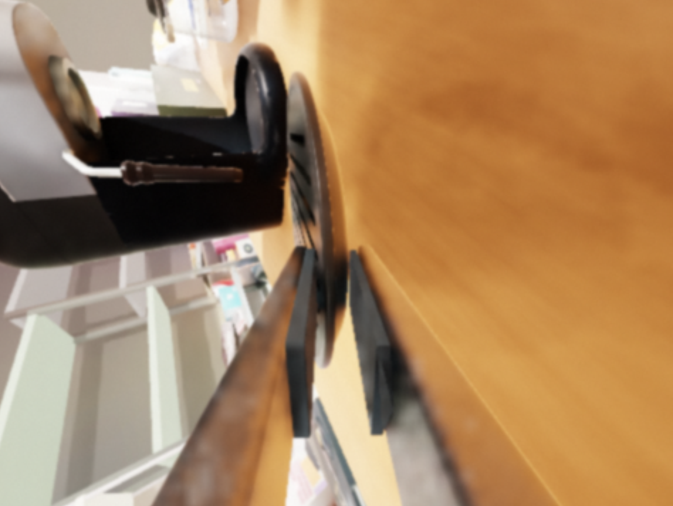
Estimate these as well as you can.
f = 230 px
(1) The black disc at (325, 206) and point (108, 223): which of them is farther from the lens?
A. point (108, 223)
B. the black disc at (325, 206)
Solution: A
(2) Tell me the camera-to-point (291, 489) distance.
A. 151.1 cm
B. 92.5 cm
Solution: B
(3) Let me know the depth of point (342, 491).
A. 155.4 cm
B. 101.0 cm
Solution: B
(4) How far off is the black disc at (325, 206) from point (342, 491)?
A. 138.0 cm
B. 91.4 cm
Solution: A
